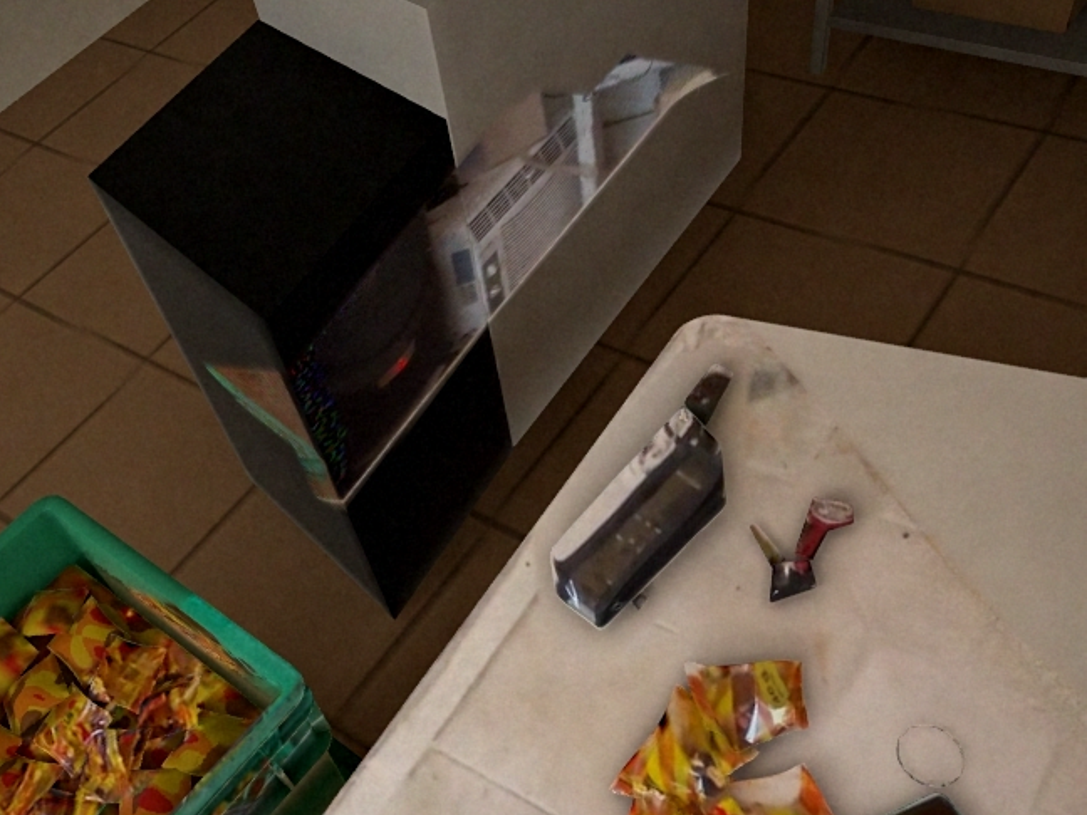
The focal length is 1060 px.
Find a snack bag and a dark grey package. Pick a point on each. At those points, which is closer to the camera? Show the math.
Snack bag: pixel (772, 691), depth: about 79.9 cm
Dark grey package: pixel (604, 542), depth: about 88.7 cm
Depths: 79.9 < 88.7
Closer: snack bag
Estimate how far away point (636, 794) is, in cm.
78.0
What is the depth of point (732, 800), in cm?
76.5
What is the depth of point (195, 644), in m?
1.091
